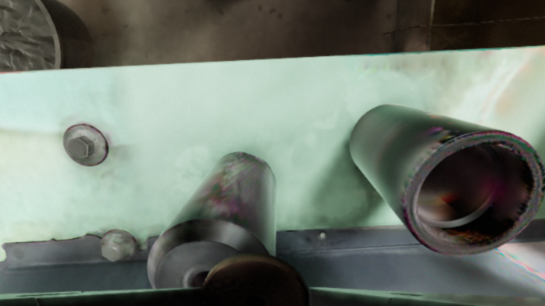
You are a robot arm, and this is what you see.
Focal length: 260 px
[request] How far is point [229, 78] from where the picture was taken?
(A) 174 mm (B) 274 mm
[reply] A
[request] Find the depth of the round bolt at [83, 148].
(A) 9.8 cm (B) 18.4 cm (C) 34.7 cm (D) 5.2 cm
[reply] B
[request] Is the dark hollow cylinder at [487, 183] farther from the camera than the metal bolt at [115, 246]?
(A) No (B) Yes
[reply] A
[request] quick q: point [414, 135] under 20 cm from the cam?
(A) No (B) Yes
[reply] B
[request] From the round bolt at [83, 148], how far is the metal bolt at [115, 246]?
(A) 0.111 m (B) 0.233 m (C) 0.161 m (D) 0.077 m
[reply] D
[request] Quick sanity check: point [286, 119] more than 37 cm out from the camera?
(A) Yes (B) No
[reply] B
